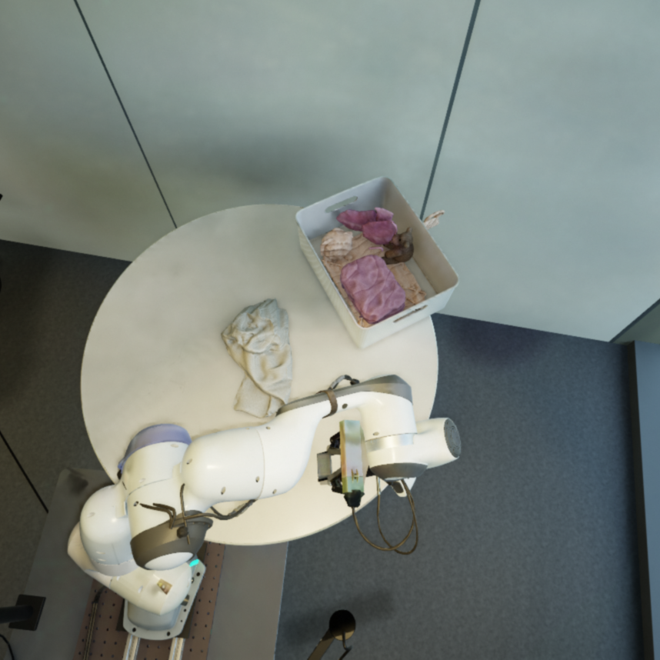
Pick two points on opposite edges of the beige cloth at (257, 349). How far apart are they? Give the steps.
Physical size: about 30.0 cm
Endpoints: (251, 305), (268, 416)
Size in the image = sqrt((268 - 251)^2 + (416 - 305)^2) = 112 px
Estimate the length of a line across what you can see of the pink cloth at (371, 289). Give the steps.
Physical size: about 13.1 cm
Endpoints: (351, 301), (394, 276)
Size in the image = sqrt((394 - 351)^2 + (301 - 276)^2) = 50 px
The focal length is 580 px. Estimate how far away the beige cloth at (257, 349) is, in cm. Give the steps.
Depth = focal length * physical size / size in the image = 580 * 30.0 / 112 = 155.4 cm
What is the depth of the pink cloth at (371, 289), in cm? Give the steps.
Depth = focal length * physical size / size in the image = 580 * 13.1 / 50 = 152.0 cm
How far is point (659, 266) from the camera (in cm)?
210.4
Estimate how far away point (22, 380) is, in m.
2.554
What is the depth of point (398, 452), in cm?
100.1
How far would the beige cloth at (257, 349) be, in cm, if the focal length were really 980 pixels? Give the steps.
Depth = focal length * physical size / size in the image = 980 * 30.0 / 112 = 262.5 cm
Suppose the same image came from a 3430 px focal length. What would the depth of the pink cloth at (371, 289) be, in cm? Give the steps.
Depth = focal length * physical size / size in the image = 3430 * 13.1 / 50 = 898.7 cm
